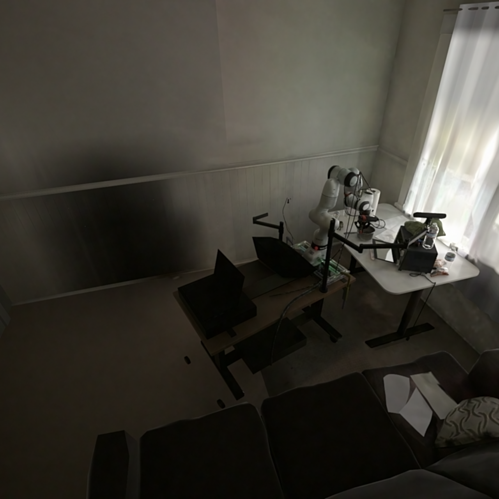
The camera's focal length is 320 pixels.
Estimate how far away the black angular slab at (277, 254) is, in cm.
251.2
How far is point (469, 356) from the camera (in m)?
2.65
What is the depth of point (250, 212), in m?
3.50
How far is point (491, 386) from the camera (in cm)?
189.8
